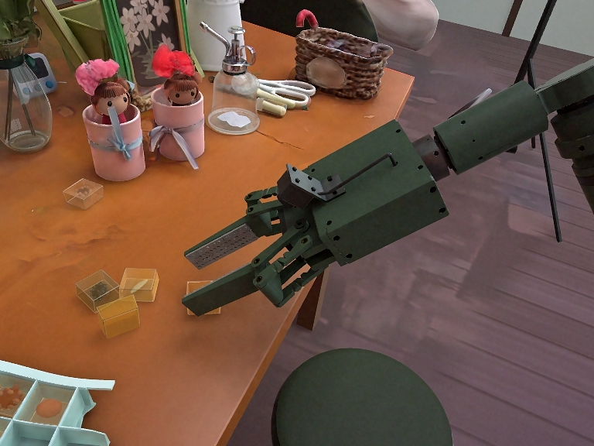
**Question:** what is the distance from camera to the brown wicker basket at x=316, y=56 minus the distance to the transparent block at x=145, y=284
Give it in cm. Roughly is fine.
**Answer:** 39

**Question:** Estimate the distance that separates the point at x=412, y=279 and the brown wicker basket at x=316, y=56. Give it in cm. Roughly is fine.
**Answer:** 95

**Question:** Distance of the pink pot at x=110, y=136 from the lens (cm)? Roughly is fine.
**Answer:** 55

**Question:** hey which is further back, the light blue tray at x=16, y=430 or the clear spray bottle at x=230, y=104
**Answer:** clear spray bottle

